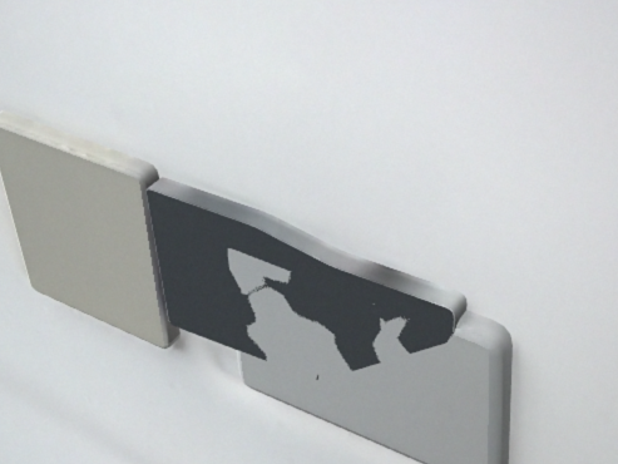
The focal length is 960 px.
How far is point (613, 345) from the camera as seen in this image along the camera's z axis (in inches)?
10.90

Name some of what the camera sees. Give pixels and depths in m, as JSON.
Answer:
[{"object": "beige wall plate", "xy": [94, 258], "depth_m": 0.392}]

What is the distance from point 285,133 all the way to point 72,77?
94mm

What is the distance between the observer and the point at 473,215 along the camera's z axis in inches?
11.01

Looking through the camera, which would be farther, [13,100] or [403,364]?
[13,100]

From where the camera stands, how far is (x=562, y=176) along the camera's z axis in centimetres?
25.6

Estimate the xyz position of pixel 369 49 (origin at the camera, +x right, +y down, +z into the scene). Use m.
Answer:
(0.017, -0.051, 0.268)

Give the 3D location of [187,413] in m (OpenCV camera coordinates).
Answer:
(-0.055, 0.082, 0.434)

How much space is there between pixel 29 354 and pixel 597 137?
341 mm

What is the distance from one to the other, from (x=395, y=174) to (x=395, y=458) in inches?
5.04

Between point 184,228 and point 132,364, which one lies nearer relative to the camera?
point 184,228

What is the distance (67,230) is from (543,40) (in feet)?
0.74

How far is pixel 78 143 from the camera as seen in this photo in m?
0.36

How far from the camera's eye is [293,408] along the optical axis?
0.38m

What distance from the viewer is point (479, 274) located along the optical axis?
0.29m

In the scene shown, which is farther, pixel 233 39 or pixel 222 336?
pixel 222 336

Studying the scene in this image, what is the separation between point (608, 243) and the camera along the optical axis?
259mm

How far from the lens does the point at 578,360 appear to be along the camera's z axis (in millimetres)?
287
